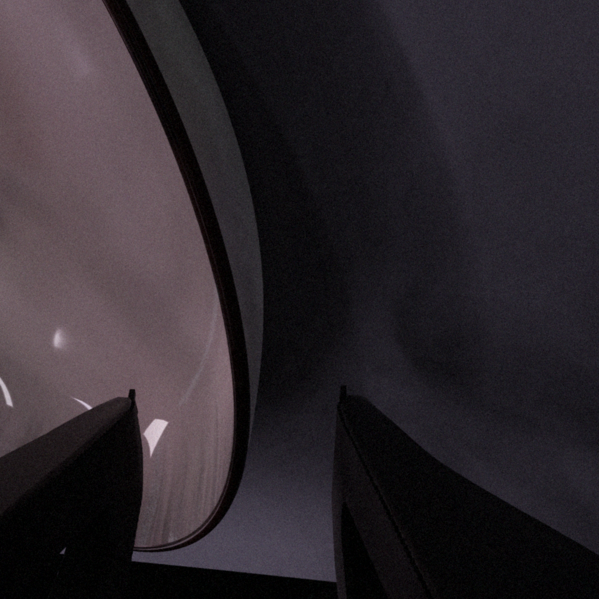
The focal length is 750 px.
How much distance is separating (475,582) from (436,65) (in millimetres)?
65

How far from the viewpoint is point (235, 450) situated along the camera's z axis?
111mm

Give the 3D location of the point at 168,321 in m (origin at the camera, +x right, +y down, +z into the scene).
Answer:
(-0.026, 0.004, 0.150)

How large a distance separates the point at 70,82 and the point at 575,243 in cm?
8.5

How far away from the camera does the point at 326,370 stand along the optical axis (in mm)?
142

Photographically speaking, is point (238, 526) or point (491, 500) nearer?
point (491, 500)

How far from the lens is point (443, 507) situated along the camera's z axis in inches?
2.73

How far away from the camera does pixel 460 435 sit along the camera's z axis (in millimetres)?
131

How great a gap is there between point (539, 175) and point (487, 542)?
0.051 m

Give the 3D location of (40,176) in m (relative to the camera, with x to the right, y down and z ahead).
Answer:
(-0.051, -0.024, 0.146)

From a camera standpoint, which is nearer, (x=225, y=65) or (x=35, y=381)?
(x=225, y=65)

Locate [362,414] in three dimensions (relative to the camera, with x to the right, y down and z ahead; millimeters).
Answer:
(9, 16, 102)

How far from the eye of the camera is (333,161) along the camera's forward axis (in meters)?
0.113

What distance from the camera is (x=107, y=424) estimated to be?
0.324 ft

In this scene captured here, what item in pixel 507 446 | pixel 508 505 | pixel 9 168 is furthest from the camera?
pixel 9 168

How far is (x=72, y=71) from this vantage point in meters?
0.124

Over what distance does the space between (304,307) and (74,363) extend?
77 millimetres

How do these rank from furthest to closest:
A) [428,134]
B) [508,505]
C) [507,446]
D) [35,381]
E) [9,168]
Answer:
[35,381], [9,168], [507,446], [428,134], [508,505]

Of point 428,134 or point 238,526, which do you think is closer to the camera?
point 428,134

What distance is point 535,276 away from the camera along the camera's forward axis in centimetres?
10.4

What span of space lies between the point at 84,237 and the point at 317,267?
2.03 inches

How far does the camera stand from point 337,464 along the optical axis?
0.351 feet

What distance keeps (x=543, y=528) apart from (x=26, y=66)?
0.113 meters
